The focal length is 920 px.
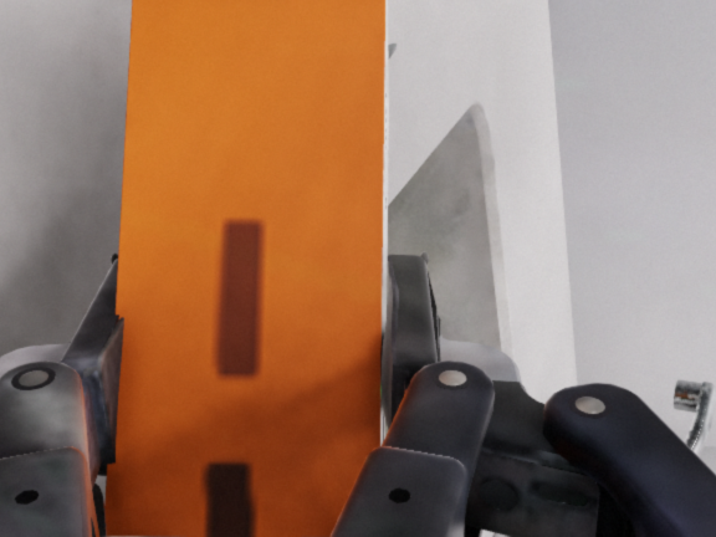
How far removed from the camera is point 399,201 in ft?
2.371

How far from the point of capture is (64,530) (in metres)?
0.097

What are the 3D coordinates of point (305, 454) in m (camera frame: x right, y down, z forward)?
(-0.008, 0.029, 0.144)

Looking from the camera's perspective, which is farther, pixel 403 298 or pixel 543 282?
pixel 543 282

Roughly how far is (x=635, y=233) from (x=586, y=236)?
0.194 ft

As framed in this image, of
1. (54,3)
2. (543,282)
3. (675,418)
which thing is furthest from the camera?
(675,418)

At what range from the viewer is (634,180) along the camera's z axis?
1141 mm

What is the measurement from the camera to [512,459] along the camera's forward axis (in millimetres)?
125

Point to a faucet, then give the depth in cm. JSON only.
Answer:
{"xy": [696, 397], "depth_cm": 66.0}

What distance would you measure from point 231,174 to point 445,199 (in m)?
0.565

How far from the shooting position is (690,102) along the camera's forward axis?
3.769 feet

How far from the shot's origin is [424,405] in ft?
0.405

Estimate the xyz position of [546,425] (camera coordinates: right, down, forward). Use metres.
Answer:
(0.025, 0.021, 0.124)

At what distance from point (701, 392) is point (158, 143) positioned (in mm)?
587

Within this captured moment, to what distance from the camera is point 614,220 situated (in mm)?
1133

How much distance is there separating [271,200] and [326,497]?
48 mm

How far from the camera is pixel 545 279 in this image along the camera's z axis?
857mm

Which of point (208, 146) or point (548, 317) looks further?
point (548, 317)
